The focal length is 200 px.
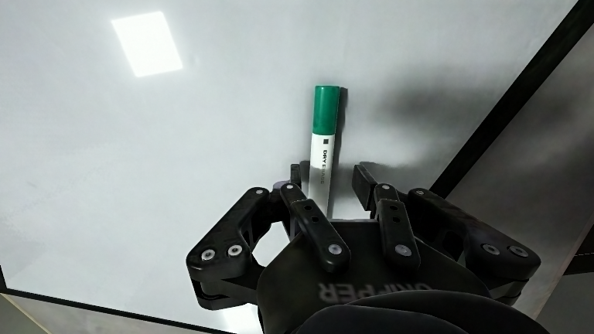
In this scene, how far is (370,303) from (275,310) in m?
0.033

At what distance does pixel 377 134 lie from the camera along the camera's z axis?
16.9cm

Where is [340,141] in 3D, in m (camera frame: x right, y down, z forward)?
(0.038, -0.022, 0.170)

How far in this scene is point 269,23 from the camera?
0.441ft

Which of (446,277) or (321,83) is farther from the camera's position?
(321,83)

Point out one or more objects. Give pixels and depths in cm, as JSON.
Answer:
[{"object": "white marker", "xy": [322, 159], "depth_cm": 15.8}]

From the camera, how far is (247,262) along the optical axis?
0.077 metres

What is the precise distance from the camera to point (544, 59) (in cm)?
14.8

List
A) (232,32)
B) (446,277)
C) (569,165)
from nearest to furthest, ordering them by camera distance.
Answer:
1. (446,277)
2. (232,32)
3. (569,165)

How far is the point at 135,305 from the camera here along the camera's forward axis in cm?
25.8

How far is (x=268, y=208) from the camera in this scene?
0.117 m

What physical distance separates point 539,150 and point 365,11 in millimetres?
219

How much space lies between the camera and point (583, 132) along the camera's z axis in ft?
0.614

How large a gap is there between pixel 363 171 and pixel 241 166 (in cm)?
10.4

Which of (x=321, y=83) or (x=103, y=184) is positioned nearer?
(x=321, y=83)

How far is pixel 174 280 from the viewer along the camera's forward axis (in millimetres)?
239

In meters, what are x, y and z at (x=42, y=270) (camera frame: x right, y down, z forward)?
(-0.292, 0.118, 0.227)

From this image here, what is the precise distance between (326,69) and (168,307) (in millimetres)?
340
